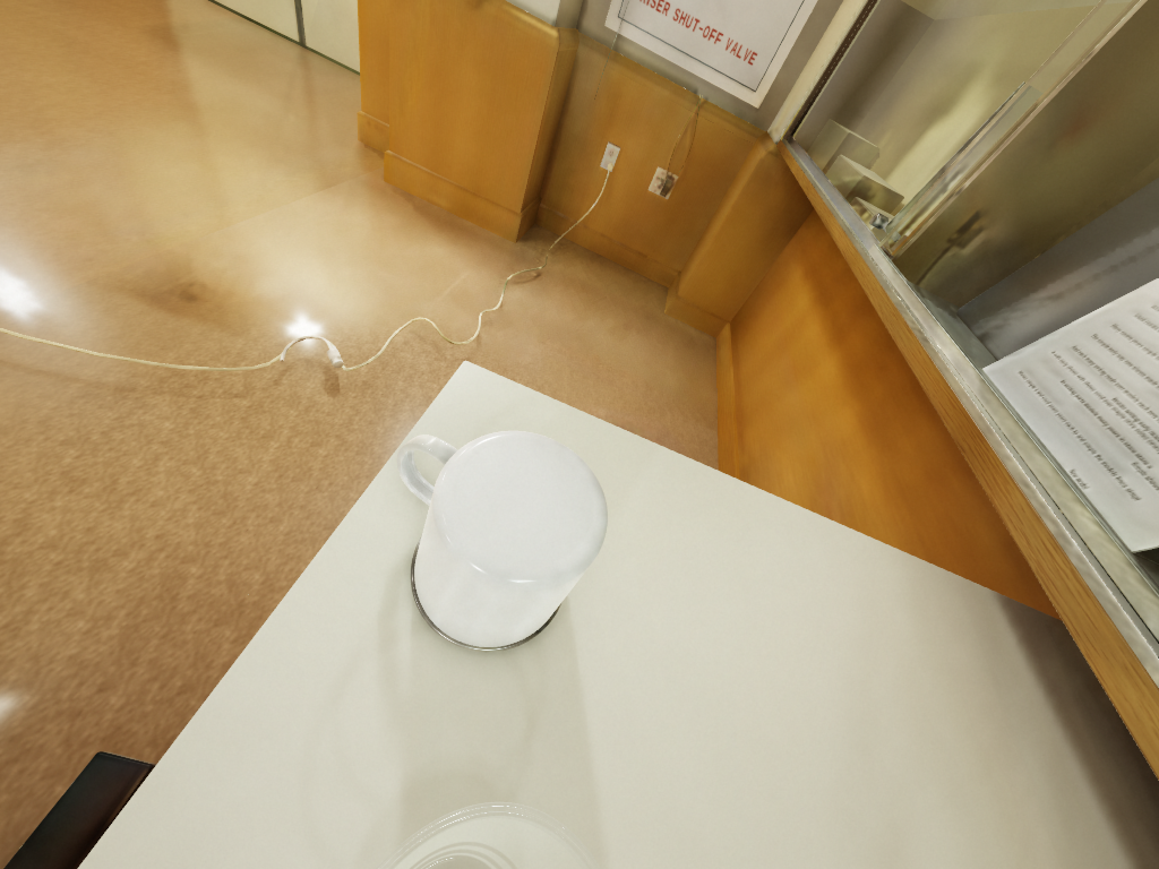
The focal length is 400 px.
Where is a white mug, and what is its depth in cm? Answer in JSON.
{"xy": [513, 524], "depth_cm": 18.4}
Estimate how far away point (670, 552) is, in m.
0.311
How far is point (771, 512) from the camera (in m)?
0.378
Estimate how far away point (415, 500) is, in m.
0.268
